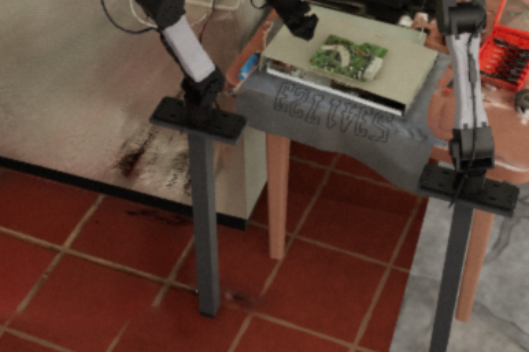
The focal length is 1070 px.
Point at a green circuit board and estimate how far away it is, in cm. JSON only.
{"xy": [369, 60], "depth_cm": 251.2}
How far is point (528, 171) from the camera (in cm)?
234.7
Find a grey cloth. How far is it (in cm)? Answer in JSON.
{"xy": [372, 140], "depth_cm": 243.0}
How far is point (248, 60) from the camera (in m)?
2.541
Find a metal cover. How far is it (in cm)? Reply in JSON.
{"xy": [392, 76], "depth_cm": 249.3}
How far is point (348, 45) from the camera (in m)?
2.539
